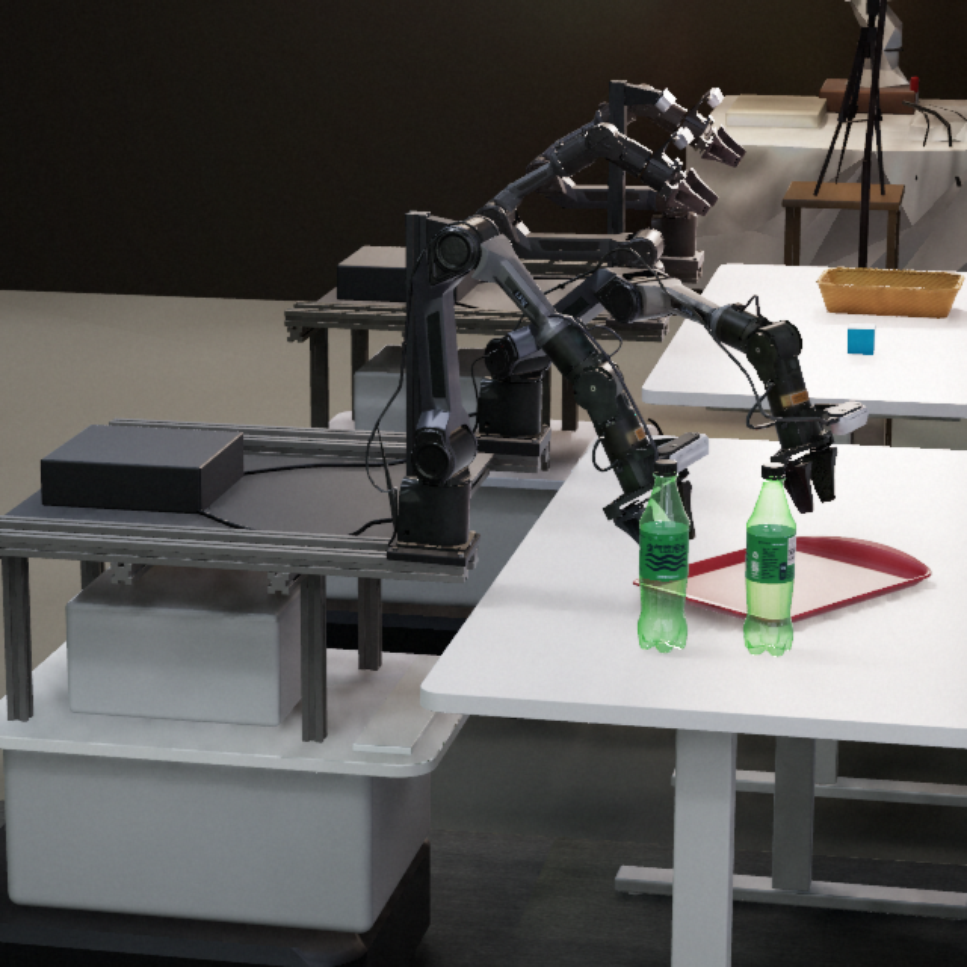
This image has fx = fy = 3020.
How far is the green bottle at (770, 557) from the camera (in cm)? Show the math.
Actual size ≈ 21.7 cm
Opposite edges: (767, 650), (773, 480)
Apparent size = √((773 − 767)² + (650 − 480)²) = 170 px
Depth = focal length × actual size / apparent size = 3020 × 21.7 / 170 = 385.5 cm
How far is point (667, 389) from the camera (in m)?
5.25
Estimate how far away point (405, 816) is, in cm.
450.4
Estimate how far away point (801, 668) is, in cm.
374.6
